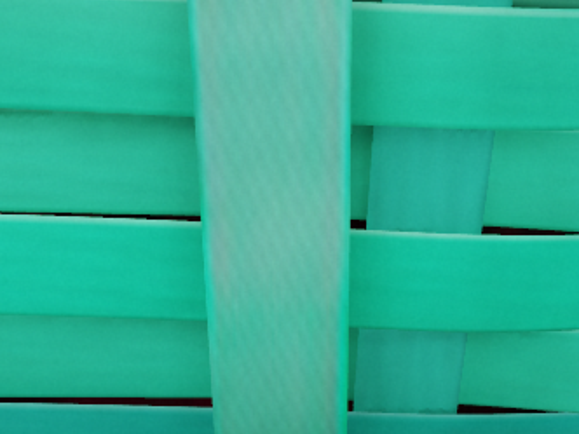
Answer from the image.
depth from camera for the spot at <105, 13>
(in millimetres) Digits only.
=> 115
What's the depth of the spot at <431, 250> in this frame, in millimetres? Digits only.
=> 126
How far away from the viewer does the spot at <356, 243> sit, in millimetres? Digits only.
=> 126
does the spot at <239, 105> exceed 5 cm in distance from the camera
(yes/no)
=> yes
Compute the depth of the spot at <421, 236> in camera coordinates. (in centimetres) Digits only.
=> 12.5
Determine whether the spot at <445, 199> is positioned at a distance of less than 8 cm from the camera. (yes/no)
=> no
